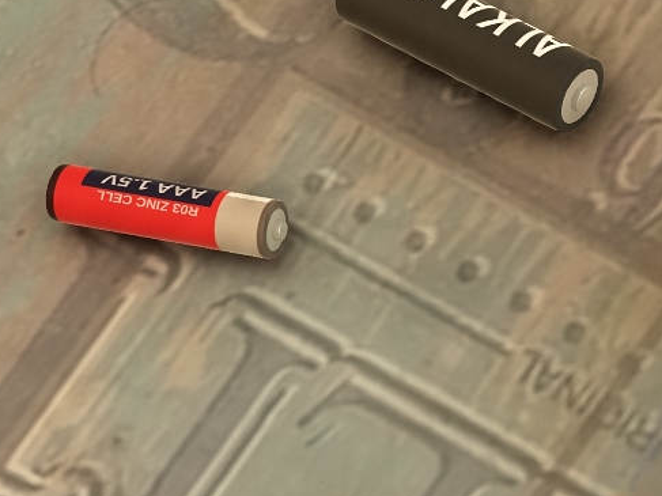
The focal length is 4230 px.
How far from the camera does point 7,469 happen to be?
0.727 metres

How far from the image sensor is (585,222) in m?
0.712

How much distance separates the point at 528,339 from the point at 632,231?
0.083 ft

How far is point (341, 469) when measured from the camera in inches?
27.82

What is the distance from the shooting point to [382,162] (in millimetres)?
730

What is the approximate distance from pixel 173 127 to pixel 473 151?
5.7 centimetres

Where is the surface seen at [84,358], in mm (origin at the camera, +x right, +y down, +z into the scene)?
(-43, 19, 732)

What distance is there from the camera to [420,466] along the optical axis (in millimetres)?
702

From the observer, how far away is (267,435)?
714 millimetres

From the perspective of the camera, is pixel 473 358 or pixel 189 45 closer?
pixel 473 358

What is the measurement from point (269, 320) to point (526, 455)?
0.055 m

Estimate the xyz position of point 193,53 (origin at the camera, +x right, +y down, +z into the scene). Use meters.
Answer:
(-0.024, -0.035, 0.752)

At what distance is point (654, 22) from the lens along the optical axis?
72.5 centimetres

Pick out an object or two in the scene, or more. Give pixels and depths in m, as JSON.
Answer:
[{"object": "red battery", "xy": [252, 230], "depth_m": 0.721}]

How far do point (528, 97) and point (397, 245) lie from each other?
1.36 inches

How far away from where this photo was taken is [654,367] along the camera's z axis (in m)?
0.696
